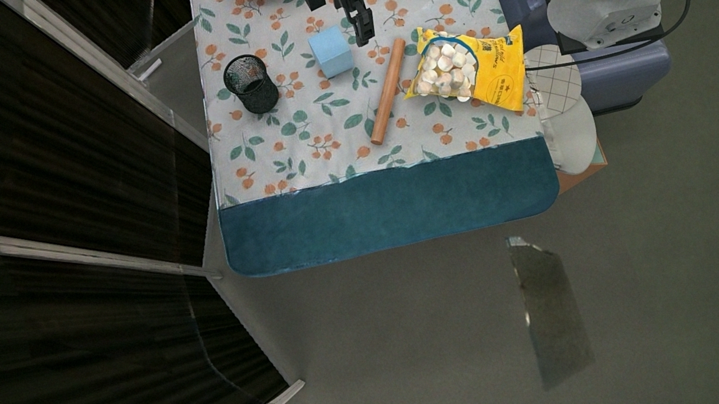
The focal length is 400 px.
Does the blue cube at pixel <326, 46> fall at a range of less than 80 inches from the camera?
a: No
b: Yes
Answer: b
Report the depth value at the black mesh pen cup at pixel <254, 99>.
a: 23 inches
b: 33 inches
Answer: b
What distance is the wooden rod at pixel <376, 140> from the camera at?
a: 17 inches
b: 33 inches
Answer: b
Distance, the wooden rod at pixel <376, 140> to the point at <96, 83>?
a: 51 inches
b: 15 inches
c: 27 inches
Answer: c
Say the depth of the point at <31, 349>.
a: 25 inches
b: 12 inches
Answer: a
